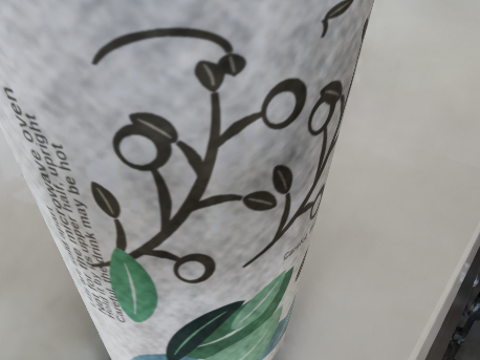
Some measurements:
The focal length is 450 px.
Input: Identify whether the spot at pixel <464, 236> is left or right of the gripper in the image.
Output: Right
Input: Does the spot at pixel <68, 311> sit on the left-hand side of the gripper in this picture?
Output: Yes
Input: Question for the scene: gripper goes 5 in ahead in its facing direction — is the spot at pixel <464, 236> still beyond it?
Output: No
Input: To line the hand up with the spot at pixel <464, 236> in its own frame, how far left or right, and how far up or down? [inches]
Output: 3.6 in right, 0.8 in down
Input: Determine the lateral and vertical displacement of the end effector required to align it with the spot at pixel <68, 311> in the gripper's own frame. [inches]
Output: 2.0 in left, 1.3 in down
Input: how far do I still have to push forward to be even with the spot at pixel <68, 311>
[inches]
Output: 2.5 in
